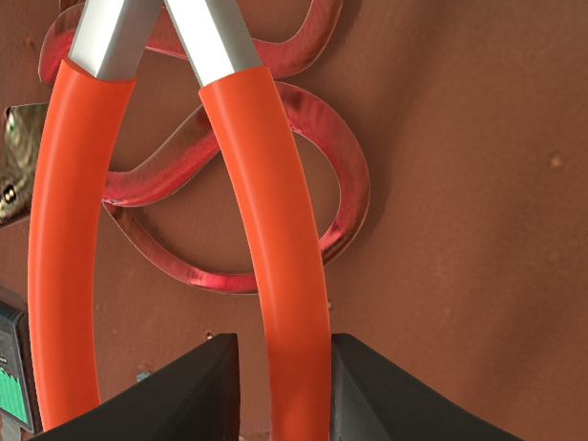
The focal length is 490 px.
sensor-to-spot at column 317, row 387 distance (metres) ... 0.06
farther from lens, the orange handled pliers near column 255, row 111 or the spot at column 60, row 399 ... spot at column 60, row 399
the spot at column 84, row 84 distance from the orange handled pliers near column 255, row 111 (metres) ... 0.02
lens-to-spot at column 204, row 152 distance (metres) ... 0.13
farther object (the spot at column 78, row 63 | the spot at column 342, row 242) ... spot at column 342, row 242
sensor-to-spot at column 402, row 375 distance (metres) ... 0.05
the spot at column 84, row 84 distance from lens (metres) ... 0.06
